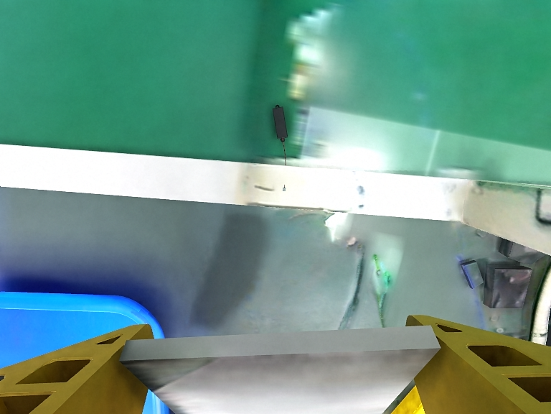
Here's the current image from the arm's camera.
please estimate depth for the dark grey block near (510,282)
The distance from the camera to the dark grey block near (510,282) is 0.257m.

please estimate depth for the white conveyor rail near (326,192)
The distance from the camera to the white conveyor rail near (326,192) is 0.256m.

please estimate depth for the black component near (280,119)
The distance from the camera to the black component near (280,119) is 0.243m.

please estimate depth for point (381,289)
The distance from the camera to point (381,289) is 0.274m.

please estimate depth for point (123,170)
The distance from the camera to point (123,170) is 0.257m.

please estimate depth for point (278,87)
The distance from the camera to point (278,87) is 0.247m.

